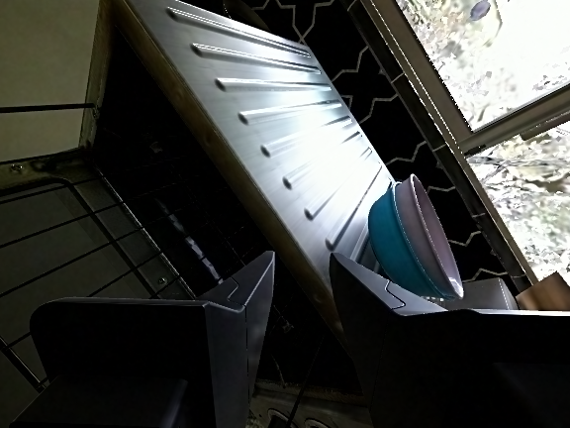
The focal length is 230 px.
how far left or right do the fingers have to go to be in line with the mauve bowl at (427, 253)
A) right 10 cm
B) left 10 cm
A
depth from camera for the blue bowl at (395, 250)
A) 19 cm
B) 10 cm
A
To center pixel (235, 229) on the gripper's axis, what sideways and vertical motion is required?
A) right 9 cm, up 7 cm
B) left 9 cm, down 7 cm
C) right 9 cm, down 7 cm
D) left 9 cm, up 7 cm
B
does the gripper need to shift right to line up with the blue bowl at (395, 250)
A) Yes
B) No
A
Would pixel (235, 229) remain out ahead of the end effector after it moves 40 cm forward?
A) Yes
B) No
B
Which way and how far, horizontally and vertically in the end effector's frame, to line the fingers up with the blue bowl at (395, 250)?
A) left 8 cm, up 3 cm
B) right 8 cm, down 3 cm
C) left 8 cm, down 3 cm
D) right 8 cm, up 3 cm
B
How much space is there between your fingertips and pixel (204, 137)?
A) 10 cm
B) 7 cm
A
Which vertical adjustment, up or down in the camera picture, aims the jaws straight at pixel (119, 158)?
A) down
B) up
B
